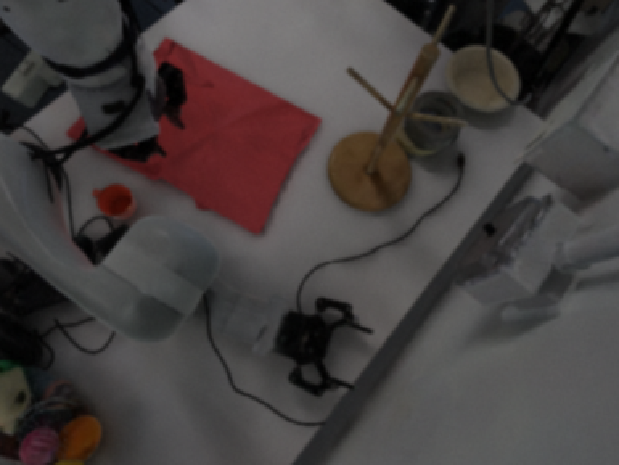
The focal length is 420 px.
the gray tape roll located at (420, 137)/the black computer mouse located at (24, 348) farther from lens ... the gray tape roll
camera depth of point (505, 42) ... 131.7 centimetres
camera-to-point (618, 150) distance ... 44.4 centimetres
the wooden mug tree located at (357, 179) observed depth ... 79.6 centimetres
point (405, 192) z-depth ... 80.2 centimetres
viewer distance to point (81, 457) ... 61.5 centimetres
